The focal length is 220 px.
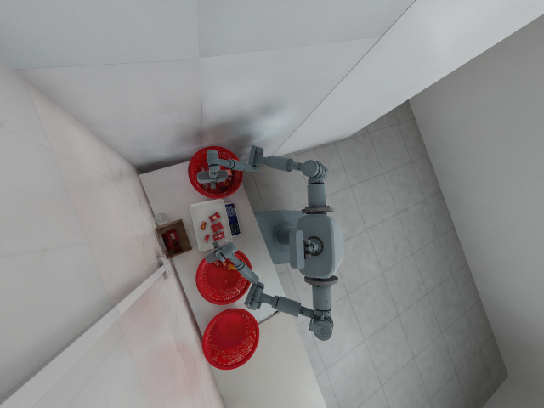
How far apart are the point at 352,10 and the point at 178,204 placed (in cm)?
129.9

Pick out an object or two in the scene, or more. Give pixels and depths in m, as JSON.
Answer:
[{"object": "red basket", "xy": [234, 330], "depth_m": 1.444}, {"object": "white tray", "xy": [218, 205], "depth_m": 1.406}, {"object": "brown box", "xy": [183, 238], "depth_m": 1.407}]

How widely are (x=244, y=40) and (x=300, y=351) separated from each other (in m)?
1.846

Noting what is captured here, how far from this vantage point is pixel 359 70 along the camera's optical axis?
1.110 m

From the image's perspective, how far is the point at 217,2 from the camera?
512 mm

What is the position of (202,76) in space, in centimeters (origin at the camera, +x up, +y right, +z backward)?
(43.9, -23.8, -74.1)

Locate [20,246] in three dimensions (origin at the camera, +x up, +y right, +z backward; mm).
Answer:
(-71, -422, -363)

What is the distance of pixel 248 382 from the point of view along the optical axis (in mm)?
1439

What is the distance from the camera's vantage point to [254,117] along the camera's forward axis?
4.025 feet

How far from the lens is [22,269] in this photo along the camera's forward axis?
1.148 feet

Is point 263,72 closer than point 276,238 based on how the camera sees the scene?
Yes

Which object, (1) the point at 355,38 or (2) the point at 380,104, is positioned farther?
(2) the point at 380,104

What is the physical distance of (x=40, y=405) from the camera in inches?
11.82

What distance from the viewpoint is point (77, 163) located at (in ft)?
2.180

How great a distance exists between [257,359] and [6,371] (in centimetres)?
148.7

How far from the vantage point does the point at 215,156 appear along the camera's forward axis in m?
1.012

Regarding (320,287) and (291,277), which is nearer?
(320,287)

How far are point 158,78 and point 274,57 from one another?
40.0 centimetres
